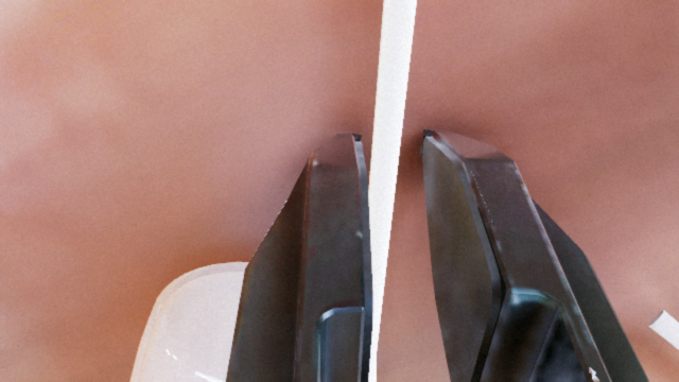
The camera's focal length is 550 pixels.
> Which one is farther, camera-wise: the paper strip at pixel (657, 325) or point (613, 325)?
1) point (613, 325)
2) the paper strip at pixel (657, 325)
2)
> Which one is farther, camera-wise: point (458, 69) or point (353, 229)?
1) point (458, 69)
2) point (353, 229)
1)
> Which one is farther, camera-wise: point (451, 287) or point (546, 141)?
1) point (451, 287)
2) point (546, 141)
2)
